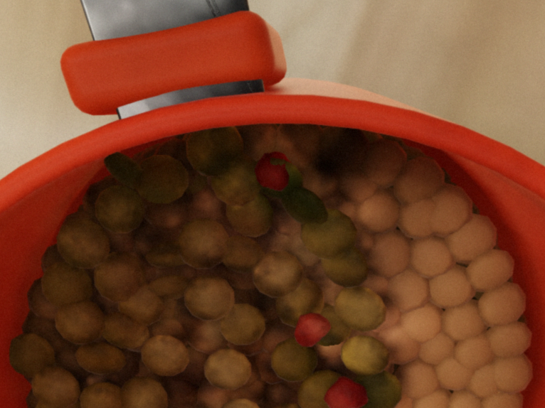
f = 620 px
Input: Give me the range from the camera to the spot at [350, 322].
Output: Estimated at 73 millimeters.
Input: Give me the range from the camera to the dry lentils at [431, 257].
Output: Estimated at 72 millimeters.
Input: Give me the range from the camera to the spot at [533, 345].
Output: Estimated at 82 millimeters.
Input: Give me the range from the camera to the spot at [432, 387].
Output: Estimated at 78 millimeters.
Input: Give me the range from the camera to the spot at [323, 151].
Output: Estimated at 70 millimeters.
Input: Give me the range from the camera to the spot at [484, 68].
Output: Estimated at 125 millimeters.
